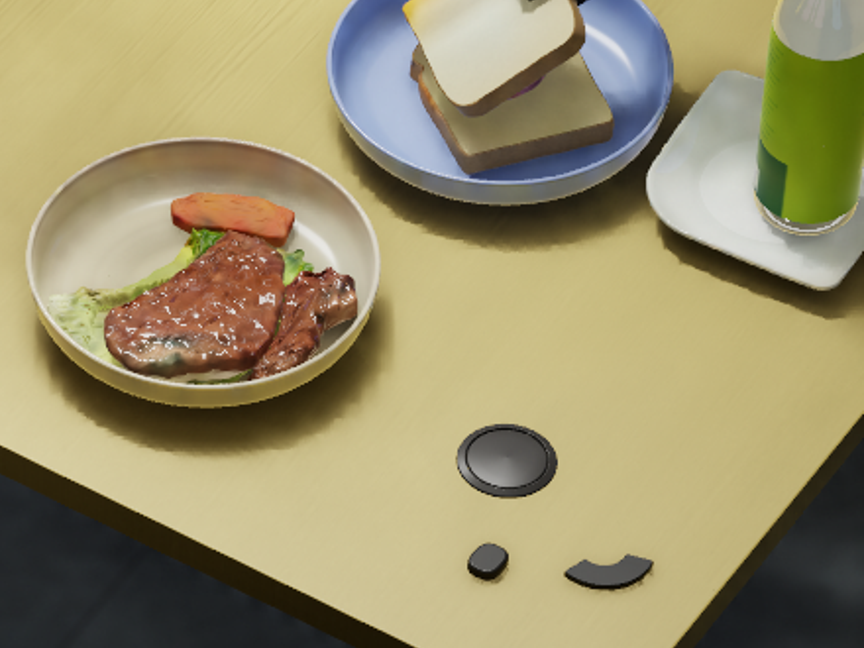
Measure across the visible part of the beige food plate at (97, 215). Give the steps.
Physical size ≈ 20.7 cm
Edge pixels: (27, 271), (380, 271)
Size in the image = 380 - 27 = 353 px
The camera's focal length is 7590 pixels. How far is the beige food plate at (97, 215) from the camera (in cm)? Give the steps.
Depth = focal length * physical size / size in the image = 7590 * 20.7 / 353 = 445.1 cm
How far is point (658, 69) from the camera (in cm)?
457.2
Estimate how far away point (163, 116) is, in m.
4.576
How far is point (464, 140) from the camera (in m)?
4.529
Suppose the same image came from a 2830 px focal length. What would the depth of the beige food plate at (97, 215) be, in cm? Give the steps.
Depth = focal length * physical size / size in the image = 2830 * 20.7 / 353 = 166.0 cm
